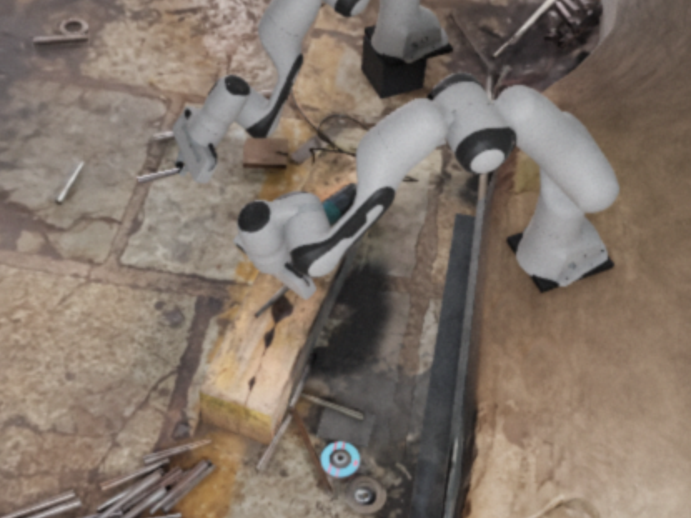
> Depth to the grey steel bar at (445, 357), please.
2.32 m
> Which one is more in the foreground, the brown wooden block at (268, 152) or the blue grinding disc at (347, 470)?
The blue grinding disc
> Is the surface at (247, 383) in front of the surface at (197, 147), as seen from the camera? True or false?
True
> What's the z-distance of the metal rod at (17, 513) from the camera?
2.03 m
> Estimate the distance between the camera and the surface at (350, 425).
2.19 m
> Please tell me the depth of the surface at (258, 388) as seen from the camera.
2.09 m
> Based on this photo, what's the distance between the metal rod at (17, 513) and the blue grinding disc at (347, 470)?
0.68 m
